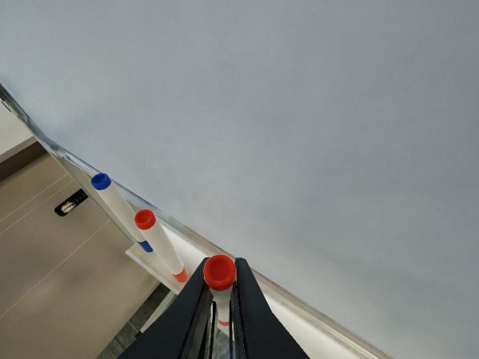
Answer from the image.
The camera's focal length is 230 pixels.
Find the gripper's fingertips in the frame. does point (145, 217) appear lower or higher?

Point (145, 217) is higher in the frame.

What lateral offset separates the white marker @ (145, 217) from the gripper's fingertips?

Something like 4 centimetres to the left.

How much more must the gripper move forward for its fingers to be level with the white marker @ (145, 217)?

3 centimetres more.

